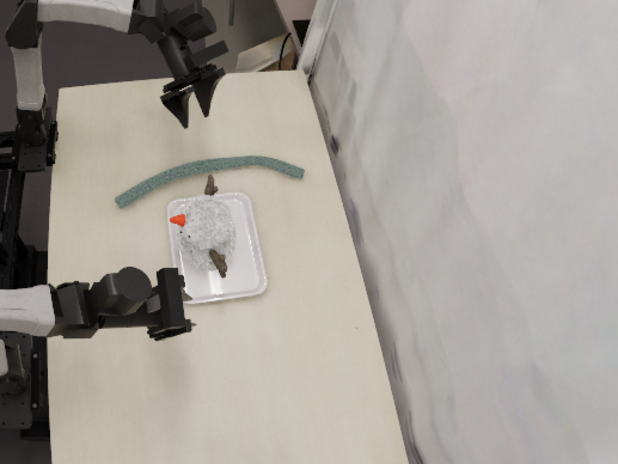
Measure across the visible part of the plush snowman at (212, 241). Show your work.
Physical size ≈ 15.3 cm
Edges: (189, 202), (227, 268)
Size in the image = √((227 − 189)² + (268 − 202)²) = 76 px
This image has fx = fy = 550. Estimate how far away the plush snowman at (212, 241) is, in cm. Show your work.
Distance = focal length × physical size ÷ size in the image = 550 × 15.3 ÷ 76 = 110.7 cm
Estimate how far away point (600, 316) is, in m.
0.502
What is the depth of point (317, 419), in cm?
103.3
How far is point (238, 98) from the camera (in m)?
1.459
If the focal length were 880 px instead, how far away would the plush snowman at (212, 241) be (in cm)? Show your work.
Distance = focal length × physical size ÷ size in the image = 880 × 15.3 ÷ 76 = 177.2 cm
